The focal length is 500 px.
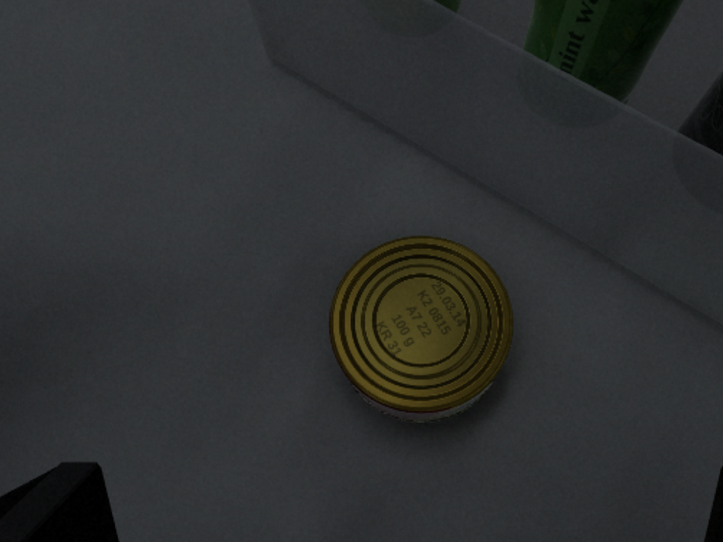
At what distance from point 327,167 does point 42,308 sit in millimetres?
151

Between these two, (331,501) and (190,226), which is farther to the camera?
(190,226)

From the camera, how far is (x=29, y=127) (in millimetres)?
300

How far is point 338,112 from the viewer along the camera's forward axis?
11.13 inches

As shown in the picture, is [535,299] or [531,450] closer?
[531,450]

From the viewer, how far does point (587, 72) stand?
221 mm

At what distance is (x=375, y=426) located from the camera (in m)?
0.217

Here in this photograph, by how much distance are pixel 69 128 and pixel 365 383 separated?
0.223 metres

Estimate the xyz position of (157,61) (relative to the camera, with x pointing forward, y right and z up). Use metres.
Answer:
(0.309, -0.113, 0.118)

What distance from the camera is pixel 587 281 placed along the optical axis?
0.756 ft

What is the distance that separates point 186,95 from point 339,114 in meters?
0.086

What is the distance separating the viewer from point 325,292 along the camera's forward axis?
0.244m

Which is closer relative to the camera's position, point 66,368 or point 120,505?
point 120,505

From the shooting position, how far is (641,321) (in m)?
0.220

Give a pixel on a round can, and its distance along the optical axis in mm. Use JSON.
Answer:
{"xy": [403, 352], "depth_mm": 195}

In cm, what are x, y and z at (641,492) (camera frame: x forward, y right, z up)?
(19.3, 11.7, -9.2)

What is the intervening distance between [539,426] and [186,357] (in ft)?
0.531

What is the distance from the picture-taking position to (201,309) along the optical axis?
9.74 inches
